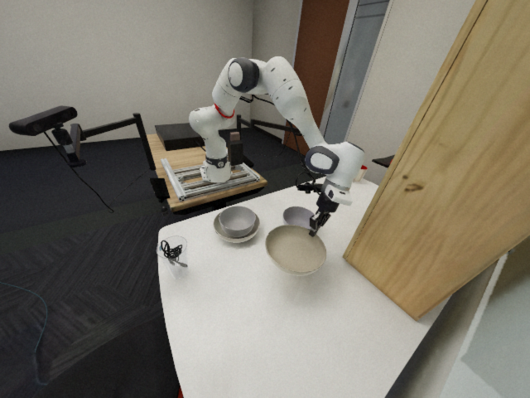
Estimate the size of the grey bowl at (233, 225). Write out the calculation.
Physical span ≈ 16.7 cm
Opposite edges: (219, 221), (254, 221)
Apparent span = 254 - 219 = 35 px
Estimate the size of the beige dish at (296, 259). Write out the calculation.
Physical span ≈ 21.5 cm
Opposite edges: (266, 250), (326, 250)
Apparent span = 326 - 266 = 60 px
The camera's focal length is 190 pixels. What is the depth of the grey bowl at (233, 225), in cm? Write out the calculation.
Depth = focal length · physical span / apparent span = 190 · 16.7 / 35 = 90.7 cm
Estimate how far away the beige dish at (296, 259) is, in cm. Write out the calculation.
Depth = focal length · physical span / apparent span = 190 · 21.5 / 60 = 68.1 cm
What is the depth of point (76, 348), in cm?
104.6
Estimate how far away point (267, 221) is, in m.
0.97
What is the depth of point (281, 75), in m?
0.58
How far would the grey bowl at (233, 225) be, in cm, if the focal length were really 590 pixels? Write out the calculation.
Depth = focal length · physical span / apparent span = 590 · 16.7 / 35 = 281.5 cm
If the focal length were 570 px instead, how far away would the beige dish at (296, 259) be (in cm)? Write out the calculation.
Depth = focal length · physical span / apparent span = 570 · 21.5 / 60 = 204.2 cm
